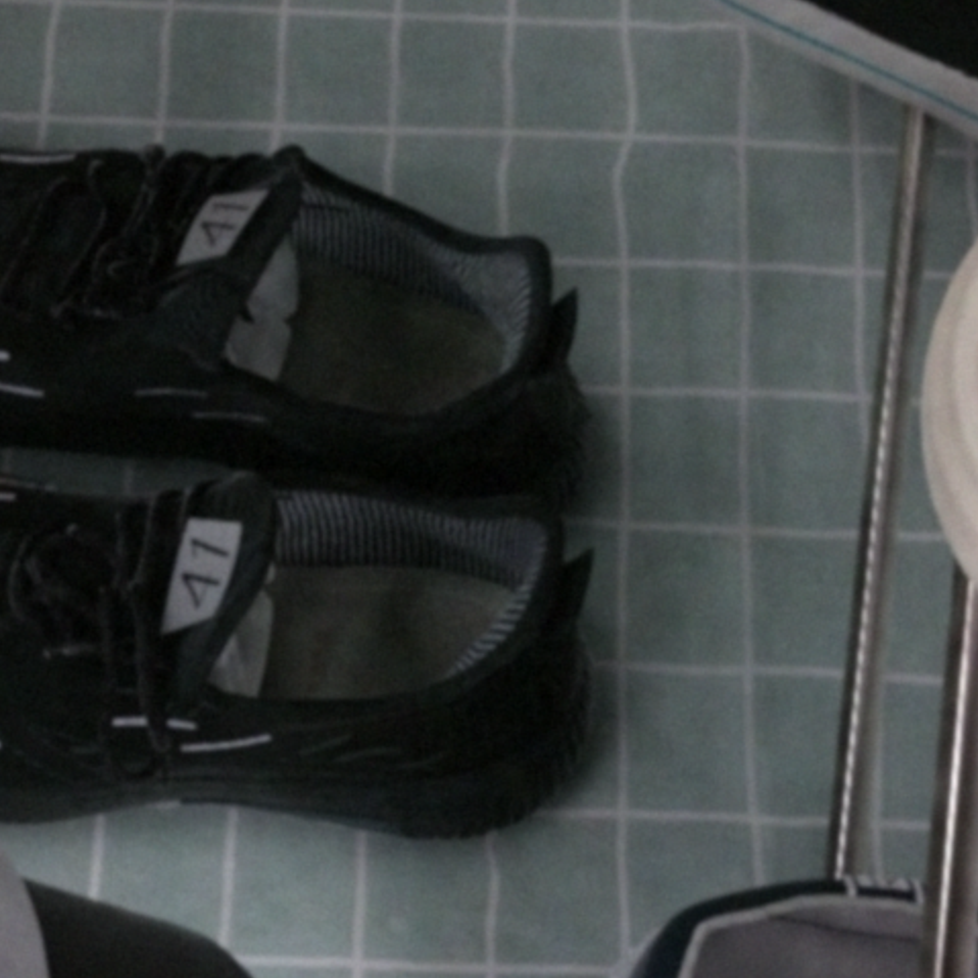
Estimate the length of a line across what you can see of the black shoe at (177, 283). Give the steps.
True size ≈ 10.0 cm
Endpoints: (157, 459), (193, 149)
Apparent size = √((193 - 157)² + (459 - 149)²) = 312 px
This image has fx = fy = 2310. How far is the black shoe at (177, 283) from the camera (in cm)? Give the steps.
Depth = focal length · true size / apparent size = 2310 · 10.0 / 312 = 74.0 cm
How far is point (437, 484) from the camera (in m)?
0.691
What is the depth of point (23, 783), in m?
0.670
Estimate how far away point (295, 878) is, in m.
0.691
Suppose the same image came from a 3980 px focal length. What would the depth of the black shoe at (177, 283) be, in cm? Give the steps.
Depth = focal length · true size / apparent size = 3980 · 10.0 / 312 = 127.6 cm
